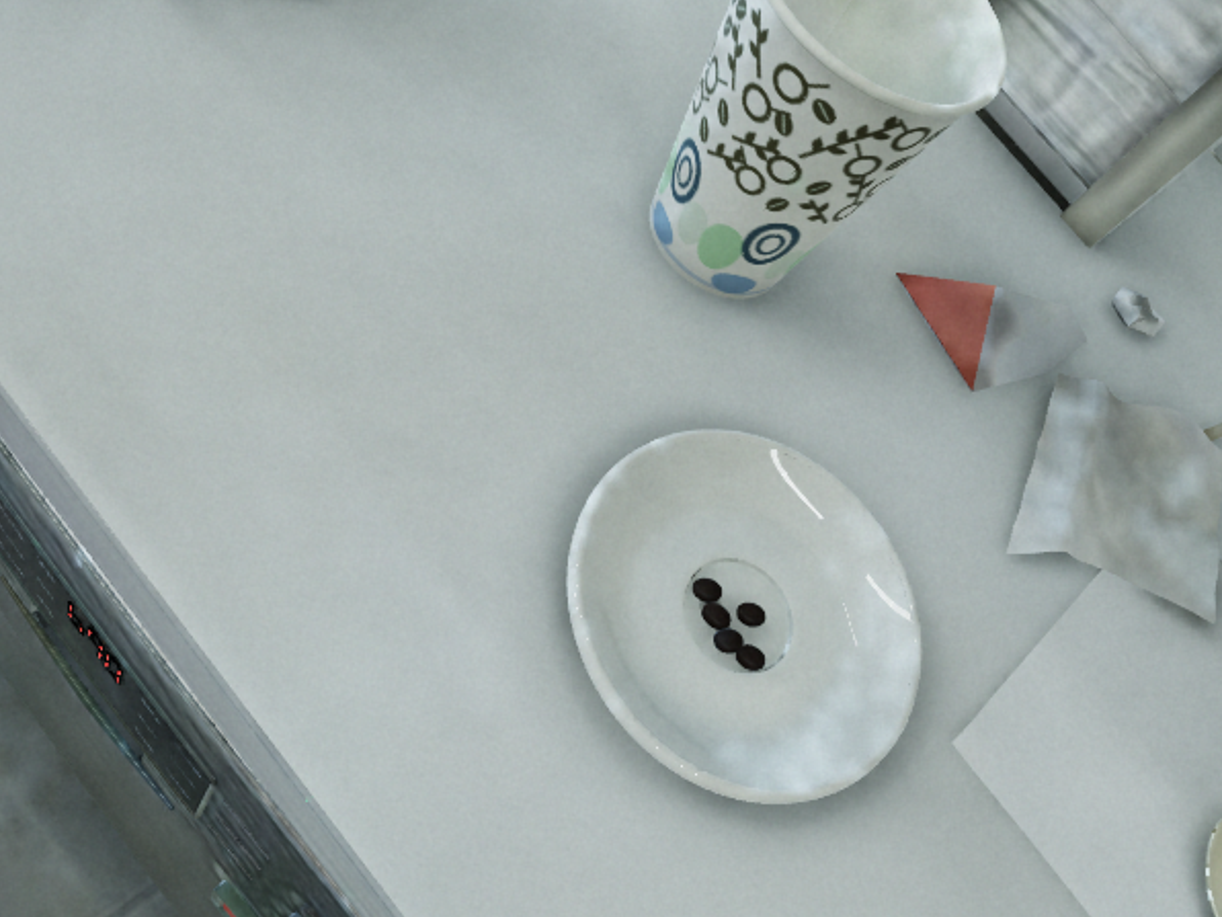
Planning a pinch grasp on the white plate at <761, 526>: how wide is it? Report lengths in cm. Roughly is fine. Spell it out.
twelve centimetres

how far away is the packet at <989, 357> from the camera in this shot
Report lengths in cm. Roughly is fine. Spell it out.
forty-three centimetres

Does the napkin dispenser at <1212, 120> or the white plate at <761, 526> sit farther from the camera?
the napkin dispenser

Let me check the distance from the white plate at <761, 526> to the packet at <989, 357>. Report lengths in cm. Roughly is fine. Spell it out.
fifteen centimetres

